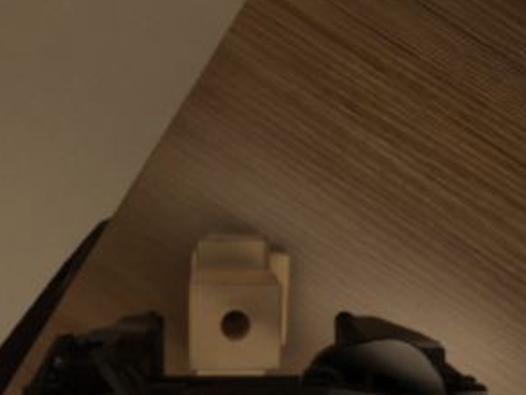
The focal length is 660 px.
Prompt: Depth estimate for the wooden block @ column 253, row 296, please. Measure in inches.
Response: 8.5 inches

Prompt: How wide do my fingers need to spread to hold the wooden block @ column 253, row 296, in inches?
Response: 1.2 inches

